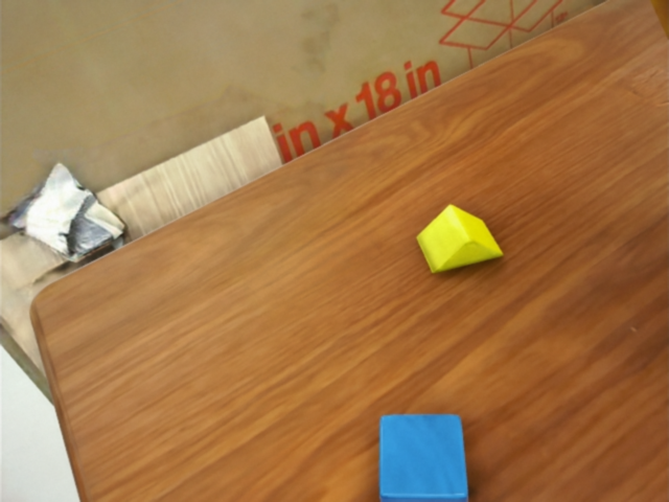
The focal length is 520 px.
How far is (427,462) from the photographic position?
0.18 meters

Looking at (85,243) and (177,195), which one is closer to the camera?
(85,243)

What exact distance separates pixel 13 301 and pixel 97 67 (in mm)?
158

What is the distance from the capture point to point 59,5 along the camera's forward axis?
29.5 centimetres

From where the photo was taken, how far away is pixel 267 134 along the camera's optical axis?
0.38 metres

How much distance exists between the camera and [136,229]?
357 millimetres

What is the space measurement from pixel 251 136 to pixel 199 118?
0.127ft

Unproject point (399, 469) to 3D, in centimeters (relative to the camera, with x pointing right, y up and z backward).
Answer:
(2.3, -7.6, -18.1)

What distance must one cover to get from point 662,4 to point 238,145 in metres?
0.27

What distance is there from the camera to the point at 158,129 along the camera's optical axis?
1.132ft

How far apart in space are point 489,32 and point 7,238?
40.3cm

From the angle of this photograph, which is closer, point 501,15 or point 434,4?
point 434,4

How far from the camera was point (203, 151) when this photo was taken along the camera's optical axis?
14.20 inches

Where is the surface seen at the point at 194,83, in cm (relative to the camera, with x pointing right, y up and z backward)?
(-9.3, 11.2, -34.6)

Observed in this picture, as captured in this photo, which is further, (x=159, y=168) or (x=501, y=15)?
(x=501, y=15)

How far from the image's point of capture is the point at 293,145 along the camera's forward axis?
396 mm

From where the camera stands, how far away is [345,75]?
15.60 inches
